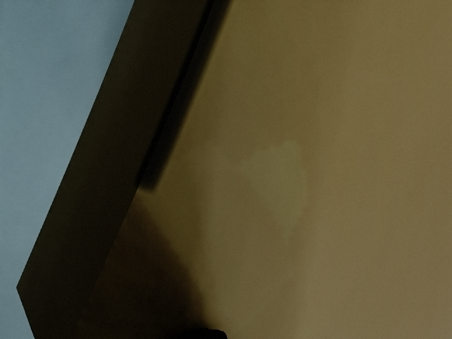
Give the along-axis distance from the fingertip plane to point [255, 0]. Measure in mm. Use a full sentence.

The approach-axis offset between the TCP and point [255, 0] is 18 mm.

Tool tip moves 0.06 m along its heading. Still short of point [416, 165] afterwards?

No

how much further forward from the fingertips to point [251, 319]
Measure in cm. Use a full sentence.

Measured along the approach axis, the fingertips are short of point [251, 319] by 1.1 cm.

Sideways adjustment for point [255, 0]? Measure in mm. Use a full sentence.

The sideways correction needed to align the end effector with point [255, 0] is 10 mm to the right.

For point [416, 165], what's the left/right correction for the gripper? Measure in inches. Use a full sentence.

To line the gripper up with point [416, 165], it needs to move 2.4 in to the right.

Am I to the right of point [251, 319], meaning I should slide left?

No

